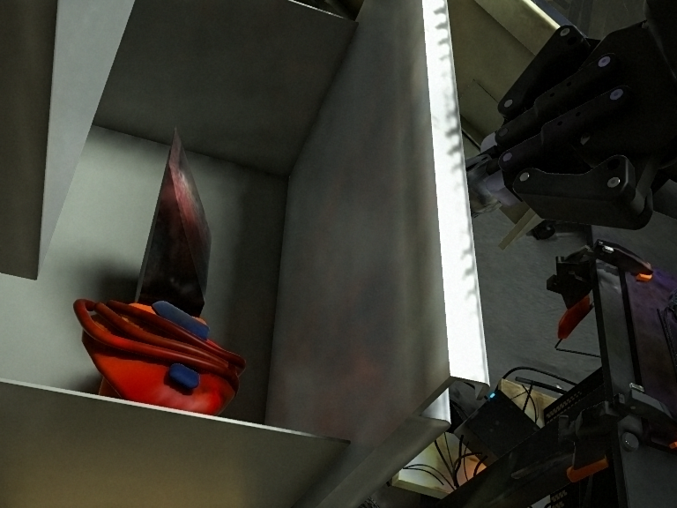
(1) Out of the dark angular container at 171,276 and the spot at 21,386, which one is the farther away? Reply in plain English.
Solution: The dark angular container at 171,276 sits farther back.
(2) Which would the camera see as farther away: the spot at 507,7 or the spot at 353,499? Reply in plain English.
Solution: The more distant is the spot at 507,7.
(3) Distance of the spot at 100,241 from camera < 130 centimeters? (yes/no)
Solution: yes
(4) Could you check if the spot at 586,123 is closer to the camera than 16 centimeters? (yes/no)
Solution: no
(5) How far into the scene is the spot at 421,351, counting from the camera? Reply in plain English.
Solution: Looks like 29.9 centimeters.
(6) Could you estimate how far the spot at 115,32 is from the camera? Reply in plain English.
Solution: Maybe 27.8 centimeters.
